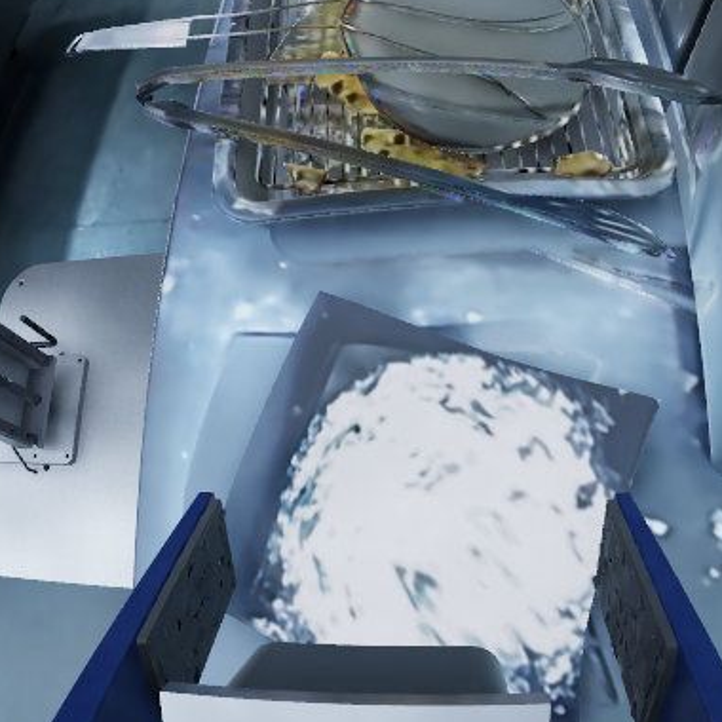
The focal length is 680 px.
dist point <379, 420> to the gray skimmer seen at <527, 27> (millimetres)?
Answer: The actual distance between point <379, 420> and the gray skimmer seen at <527, 27> is close to 282 mm.
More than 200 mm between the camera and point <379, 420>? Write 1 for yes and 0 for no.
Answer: 1
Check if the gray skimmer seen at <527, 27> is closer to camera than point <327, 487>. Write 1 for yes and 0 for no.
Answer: 0
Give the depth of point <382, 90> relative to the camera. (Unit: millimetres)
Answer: Relative to the camera, point <382, 90> sits at a depth of 390 mm.
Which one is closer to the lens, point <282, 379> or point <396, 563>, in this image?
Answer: Depth-wise, of point <282, 379> and point <396, 563>, the nearer is point <396, 563>.
